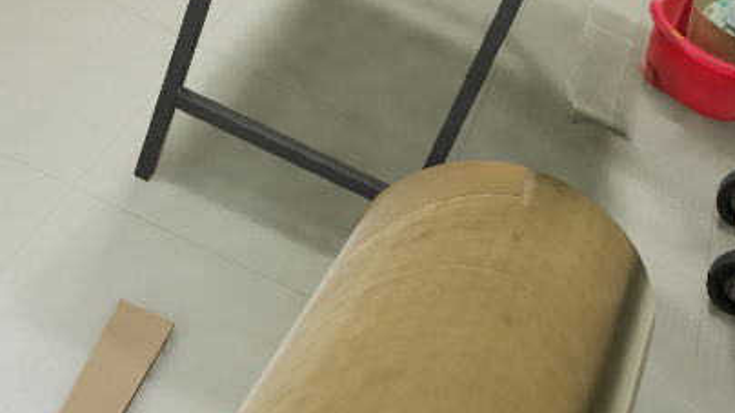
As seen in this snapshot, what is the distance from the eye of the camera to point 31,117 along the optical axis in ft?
8.63

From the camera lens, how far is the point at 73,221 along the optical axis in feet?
8.04

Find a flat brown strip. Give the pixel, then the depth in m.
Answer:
(133,361), 2.210 m

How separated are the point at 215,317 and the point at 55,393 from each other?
338mm

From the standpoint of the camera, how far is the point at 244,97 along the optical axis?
292.0 cm

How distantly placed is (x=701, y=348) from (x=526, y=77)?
0.91 metres

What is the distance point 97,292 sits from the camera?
2.34 m

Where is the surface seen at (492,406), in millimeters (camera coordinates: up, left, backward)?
(-240, -149, -1667)

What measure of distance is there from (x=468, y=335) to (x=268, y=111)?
1251 mm

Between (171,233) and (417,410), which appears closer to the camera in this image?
(417,410)

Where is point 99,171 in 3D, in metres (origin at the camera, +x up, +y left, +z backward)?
(0.061, 0.481, -2.575)

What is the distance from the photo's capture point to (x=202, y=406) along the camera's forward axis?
87.39 inches

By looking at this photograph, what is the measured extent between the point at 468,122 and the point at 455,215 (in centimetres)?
117.8

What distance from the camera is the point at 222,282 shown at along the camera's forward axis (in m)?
2.46

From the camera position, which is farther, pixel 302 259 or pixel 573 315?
pixel 302 259

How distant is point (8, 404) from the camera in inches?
82.43

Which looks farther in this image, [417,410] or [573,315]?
[573,315]

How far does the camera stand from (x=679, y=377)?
106.34 inches
